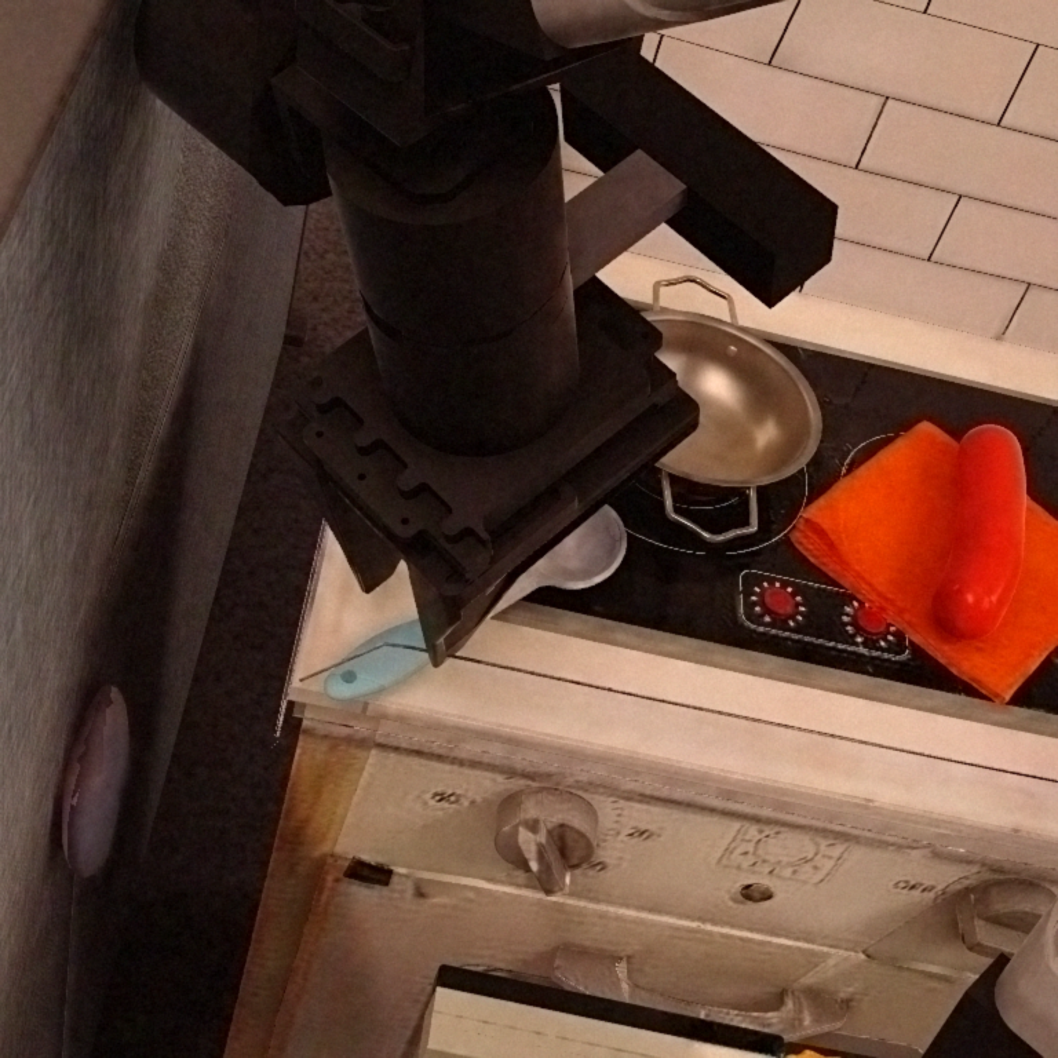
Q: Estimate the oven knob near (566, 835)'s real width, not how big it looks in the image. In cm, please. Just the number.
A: 4.0
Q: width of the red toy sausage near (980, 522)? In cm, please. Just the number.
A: 2.6
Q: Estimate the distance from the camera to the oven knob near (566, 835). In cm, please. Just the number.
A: 61.3
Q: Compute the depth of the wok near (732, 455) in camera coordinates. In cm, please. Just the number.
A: 68.6
